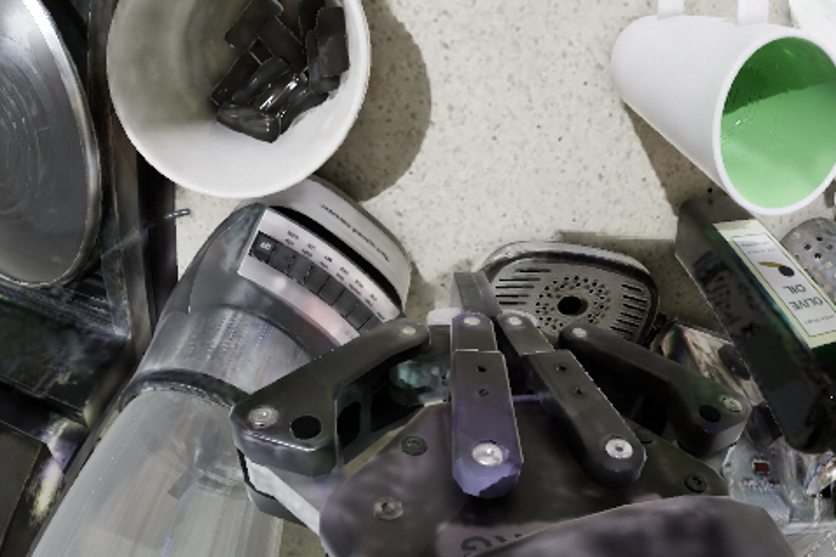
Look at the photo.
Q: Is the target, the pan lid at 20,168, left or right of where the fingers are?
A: left
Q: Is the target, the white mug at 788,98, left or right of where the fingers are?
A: right
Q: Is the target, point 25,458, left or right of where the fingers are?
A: left
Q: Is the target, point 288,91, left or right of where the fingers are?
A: left
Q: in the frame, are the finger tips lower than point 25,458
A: no
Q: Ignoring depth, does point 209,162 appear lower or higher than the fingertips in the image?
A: higher
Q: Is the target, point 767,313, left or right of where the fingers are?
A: right
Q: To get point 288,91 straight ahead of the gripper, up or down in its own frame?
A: up
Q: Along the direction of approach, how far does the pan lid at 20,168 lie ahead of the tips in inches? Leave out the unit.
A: 4.2
